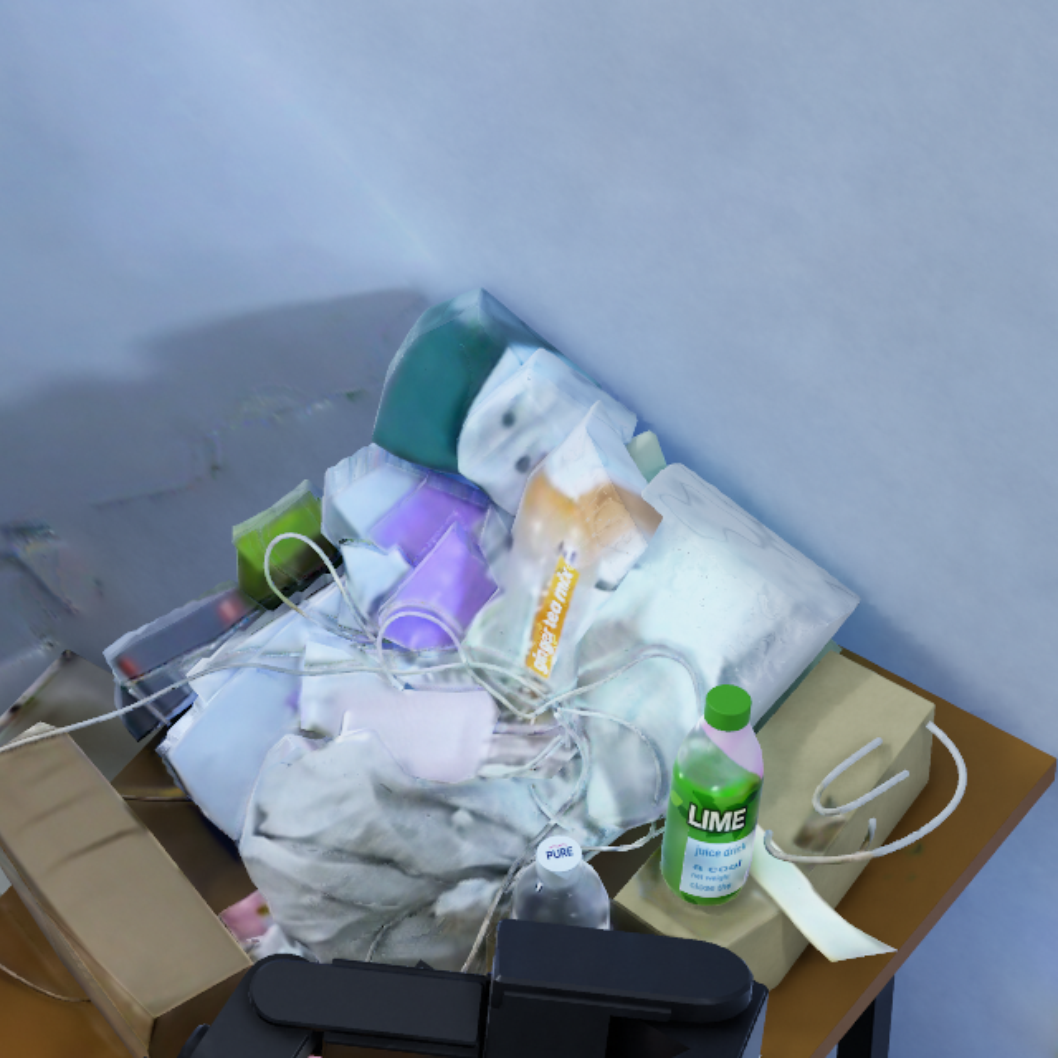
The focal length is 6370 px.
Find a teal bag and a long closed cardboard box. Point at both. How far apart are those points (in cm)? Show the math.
Teal bag: pixel (470, 324), depth ~ 465.2 cm
Long closed cardboard box: pixel (177, 944), depth ~ 441.5 cm
Gap in the image plane ~ 48.6 cm
Depth gap = 465.2 - 441.5 = 23.7 cm
Total distance = sqrt(gap in the image plane**2 + depth gap**2) = sqrt(48.6**2 + 23.7**2) = 54.1 cm
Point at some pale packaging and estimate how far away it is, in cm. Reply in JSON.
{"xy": [442, 751], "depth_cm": 440.8}
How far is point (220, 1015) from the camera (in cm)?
409.2
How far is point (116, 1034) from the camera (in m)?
4.48
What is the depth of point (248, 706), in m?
4.52
